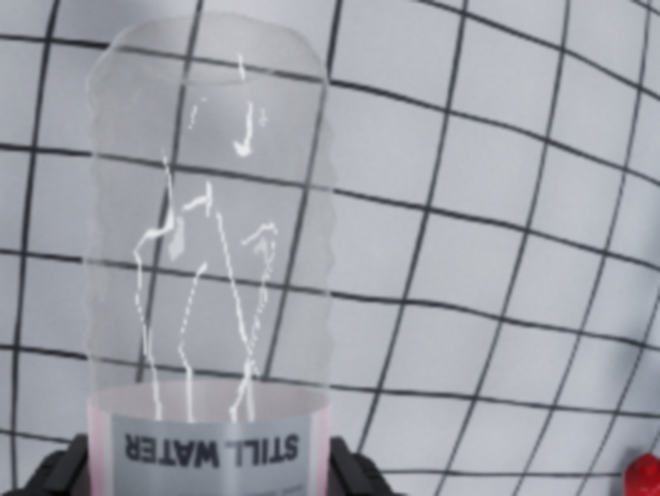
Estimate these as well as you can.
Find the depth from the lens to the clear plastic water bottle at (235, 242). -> ~110 millimeters
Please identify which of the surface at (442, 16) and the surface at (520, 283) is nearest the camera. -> the surface at (442, 16)
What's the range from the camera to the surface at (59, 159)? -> ~180 millimeters
